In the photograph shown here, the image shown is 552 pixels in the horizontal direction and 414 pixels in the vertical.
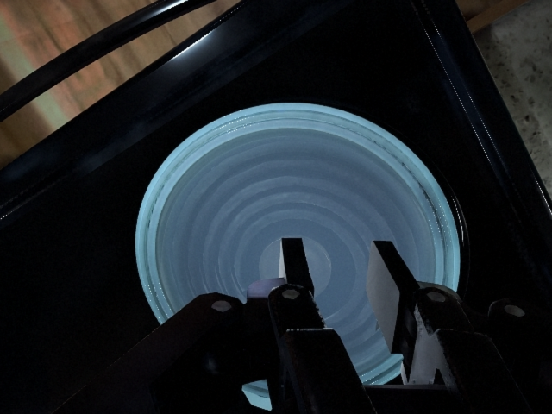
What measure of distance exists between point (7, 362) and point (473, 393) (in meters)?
0.447

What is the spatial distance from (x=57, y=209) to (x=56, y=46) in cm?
109.3

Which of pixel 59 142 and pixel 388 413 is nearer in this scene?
pixel 388 413

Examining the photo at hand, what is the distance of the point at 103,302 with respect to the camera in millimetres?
386

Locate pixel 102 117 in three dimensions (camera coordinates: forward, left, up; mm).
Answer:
(325, 118, 61)

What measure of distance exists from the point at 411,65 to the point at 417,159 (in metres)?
0.059

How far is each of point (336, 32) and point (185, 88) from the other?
103mm

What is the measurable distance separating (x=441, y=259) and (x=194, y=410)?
22.9 cm

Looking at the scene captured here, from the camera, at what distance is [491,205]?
31.2 centimetres

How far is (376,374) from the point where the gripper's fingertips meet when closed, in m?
0.203

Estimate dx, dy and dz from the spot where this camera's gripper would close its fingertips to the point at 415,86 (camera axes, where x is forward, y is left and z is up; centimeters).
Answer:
(12.4, -6.6, 9.6)

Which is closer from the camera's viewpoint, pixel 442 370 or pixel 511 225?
pixel 442 370

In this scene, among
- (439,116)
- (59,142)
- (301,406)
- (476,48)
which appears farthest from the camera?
(59,142)

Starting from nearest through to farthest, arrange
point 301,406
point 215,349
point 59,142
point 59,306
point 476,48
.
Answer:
1. point 301,406
2. point 215,349
3. point 476,48
4. point 59,142
5. point 59,306

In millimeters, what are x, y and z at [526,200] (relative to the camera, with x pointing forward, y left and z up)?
(297, -156, 4)

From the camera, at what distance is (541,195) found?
0.967 ft

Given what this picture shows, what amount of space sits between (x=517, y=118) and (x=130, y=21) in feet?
0.994

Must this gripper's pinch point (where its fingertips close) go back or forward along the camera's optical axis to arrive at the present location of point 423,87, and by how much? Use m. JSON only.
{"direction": "forward", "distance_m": 0.124}

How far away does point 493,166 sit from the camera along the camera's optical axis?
0.994ft

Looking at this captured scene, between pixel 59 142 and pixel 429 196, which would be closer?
pixel 429 196

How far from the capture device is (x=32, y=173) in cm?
34.7

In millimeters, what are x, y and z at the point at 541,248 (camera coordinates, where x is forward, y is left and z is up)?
(309, -172, -27)

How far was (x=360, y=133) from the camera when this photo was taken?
284 mm

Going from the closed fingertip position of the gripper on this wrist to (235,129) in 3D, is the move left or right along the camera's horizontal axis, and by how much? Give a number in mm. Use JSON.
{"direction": "left", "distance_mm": 46}

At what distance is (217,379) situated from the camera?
4.72 inches

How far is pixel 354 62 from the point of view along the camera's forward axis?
0.298 metres

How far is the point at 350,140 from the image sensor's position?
29.0 centimetres
